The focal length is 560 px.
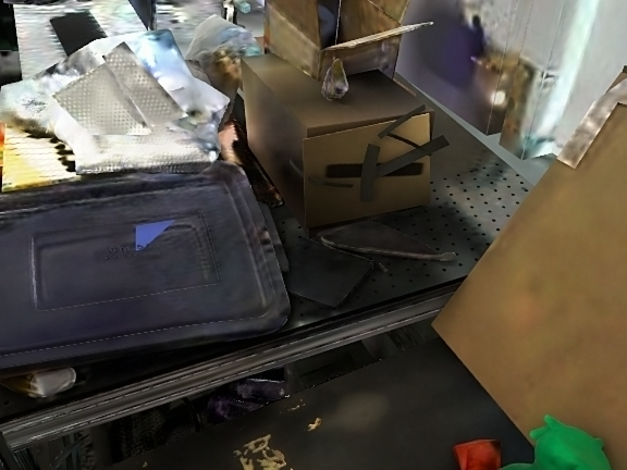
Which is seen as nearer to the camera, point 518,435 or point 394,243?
point 518,435

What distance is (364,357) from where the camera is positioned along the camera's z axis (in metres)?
1.703

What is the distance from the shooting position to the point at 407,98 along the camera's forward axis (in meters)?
0.778

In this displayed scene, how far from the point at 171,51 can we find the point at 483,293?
56.8 cm

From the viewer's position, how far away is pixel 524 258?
67.0 centimetres

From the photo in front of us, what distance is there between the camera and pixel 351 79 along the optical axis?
827 mm

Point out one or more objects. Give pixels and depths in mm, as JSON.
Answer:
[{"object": "dark purple bin lid", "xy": [221, 251], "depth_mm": 727}, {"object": "cardboard carton", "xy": [287, 121], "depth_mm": 756}, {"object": "dark grey sleeve", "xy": [380, 237], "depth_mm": 779}]

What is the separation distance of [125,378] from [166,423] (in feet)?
3.180

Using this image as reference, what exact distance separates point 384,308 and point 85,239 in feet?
1.254

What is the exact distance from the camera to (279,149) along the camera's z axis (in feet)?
2.699

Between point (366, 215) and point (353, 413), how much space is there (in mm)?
273

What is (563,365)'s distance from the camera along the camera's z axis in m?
0.605

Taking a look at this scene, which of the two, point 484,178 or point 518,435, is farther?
point 484,178

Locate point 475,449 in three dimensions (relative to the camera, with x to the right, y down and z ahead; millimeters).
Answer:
(175, 232, 603)

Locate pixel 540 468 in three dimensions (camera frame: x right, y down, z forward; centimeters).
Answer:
(21.5, 22.1, 52.6)

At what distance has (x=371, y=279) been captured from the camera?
0.728m

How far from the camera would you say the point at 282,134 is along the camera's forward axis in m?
0.791
